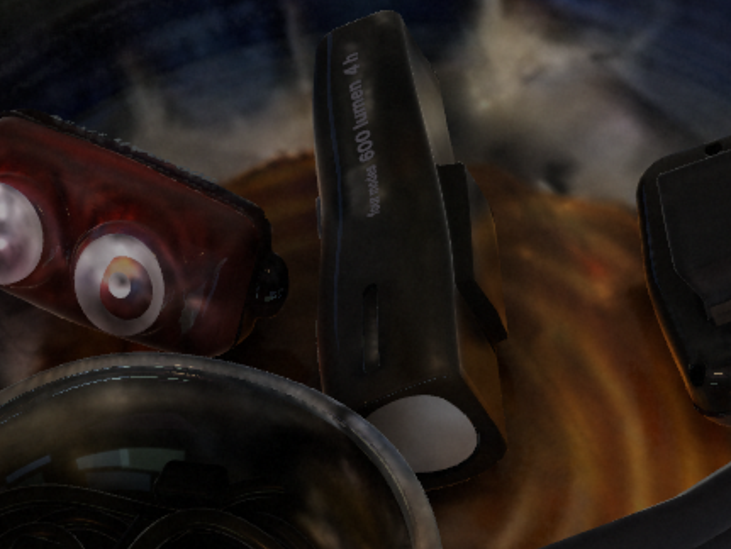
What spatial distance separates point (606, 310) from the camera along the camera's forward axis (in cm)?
45.0

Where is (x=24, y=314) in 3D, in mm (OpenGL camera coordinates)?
(-69, -8, -464)

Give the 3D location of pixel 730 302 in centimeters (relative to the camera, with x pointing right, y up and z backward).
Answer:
(6.5, -0.5, -40.8)

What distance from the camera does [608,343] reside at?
445 millimetres

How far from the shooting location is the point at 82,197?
435mm

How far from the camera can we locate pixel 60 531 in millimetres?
412

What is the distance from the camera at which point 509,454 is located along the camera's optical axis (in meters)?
0.431

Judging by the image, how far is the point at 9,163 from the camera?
44.1cm

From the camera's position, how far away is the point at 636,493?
0.425 metres

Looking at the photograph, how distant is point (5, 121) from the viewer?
44.8 cm

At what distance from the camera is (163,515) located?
0.418m
